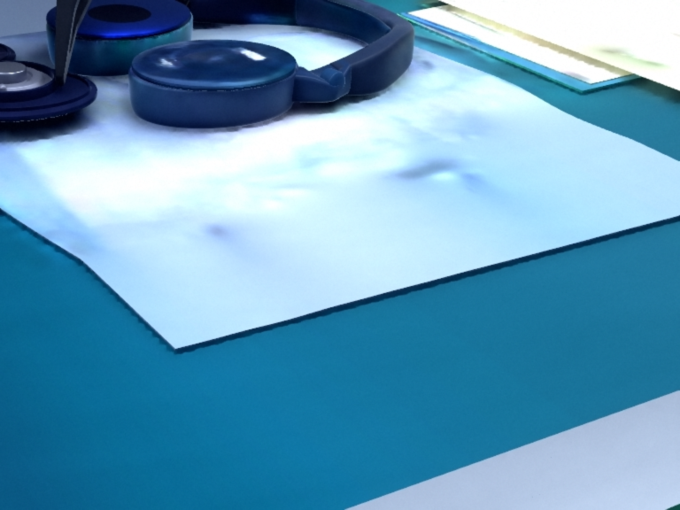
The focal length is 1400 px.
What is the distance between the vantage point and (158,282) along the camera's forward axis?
0.51 metres

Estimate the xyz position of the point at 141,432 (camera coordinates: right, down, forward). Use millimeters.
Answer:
(-61, 55, 429)

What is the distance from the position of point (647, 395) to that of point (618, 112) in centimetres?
28.3

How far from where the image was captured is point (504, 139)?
26.31 inches

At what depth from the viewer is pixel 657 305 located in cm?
52.8

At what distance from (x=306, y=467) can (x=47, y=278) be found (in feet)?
0.49

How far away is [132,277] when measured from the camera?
20.33 inches

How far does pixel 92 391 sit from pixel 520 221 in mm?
213

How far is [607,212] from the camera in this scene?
598mm

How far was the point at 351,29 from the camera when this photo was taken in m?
0.79

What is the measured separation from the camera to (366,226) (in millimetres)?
569

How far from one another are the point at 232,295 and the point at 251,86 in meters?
0.17

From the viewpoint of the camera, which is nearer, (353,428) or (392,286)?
(353,428)

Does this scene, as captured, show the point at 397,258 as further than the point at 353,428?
Yes

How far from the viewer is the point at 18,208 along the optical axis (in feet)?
1.85

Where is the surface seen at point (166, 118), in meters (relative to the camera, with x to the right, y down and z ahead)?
(-0.081, -0.064, 0.650)

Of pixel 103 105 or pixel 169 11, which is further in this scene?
pixel 169 11
